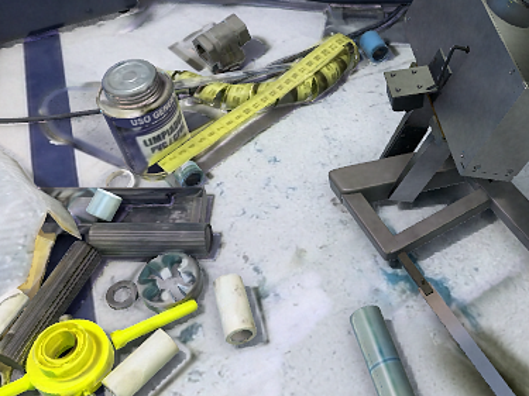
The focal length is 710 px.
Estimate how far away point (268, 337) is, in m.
0.533
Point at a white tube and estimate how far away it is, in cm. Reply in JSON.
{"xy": [154, 358], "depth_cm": 50.5}
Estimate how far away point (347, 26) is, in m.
0.757
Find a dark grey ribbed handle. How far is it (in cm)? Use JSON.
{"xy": [68, 286], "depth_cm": 54.6}
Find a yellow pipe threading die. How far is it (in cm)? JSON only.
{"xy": [64, 375], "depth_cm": 49.6}
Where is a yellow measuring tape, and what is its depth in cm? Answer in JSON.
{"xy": [284, 89], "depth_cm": 66.5}
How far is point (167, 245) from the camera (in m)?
0.567
